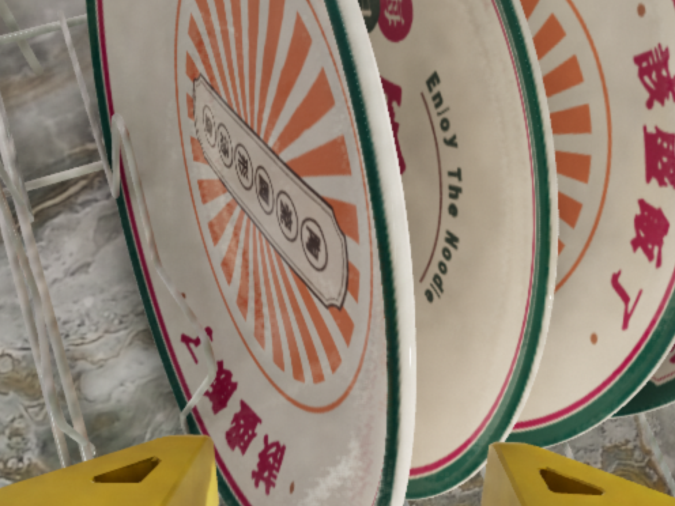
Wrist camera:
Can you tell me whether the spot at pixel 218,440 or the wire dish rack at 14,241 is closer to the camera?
The wire dish rack at 14,241, it seems.

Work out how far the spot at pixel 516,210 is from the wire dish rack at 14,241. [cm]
That's roughly 14 cm.

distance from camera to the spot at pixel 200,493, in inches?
Looks like 3 in.

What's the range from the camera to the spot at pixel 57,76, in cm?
It's roughly 32 cm from the lens.

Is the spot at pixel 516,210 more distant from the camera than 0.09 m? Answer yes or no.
Yes

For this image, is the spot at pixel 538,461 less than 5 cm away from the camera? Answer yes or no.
No

